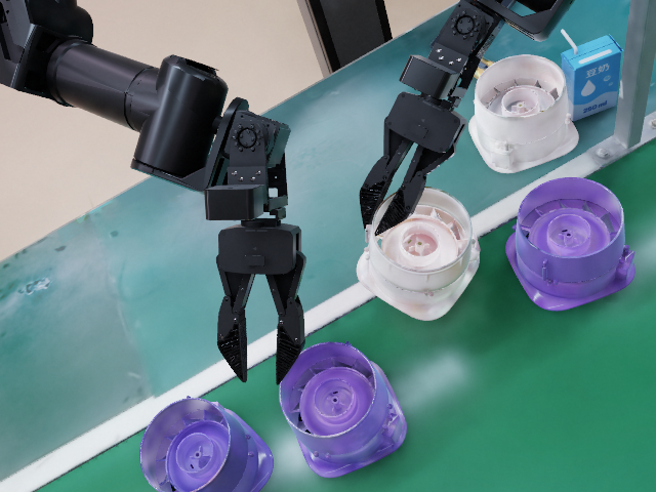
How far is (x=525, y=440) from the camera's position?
2.763 feet

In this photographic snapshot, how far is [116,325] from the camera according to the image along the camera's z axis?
3.511 ft

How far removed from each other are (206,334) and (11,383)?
12.71 inches

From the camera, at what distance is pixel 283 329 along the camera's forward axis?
2.484 ft

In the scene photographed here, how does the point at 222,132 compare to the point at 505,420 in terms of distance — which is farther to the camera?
the point at 505,420

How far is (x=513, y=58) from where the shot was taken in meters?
1.032

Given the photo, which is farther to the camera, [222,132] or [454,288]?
[454,288]

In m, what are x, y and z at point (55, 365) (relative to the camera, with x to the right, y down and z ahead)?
(-0.417, 0.183, 1.058)

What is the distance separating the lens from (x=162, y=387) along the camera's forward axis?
99.1 centimetres

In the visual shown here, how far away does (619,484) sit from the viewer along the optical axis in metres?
0.795

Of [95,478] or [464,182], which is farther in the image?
[464,182]

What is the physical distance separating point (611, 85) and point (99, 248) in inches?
32.30

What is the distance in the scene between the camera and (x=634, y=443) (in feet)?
2.668

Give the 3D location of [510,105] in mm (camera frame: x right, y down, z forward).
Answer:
(263, -205, 1054)

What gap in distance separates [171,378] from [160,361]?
0.036 meters

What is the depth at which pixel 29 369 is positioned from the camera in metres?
1.066

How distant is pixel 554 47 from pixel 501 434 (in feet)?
2.065
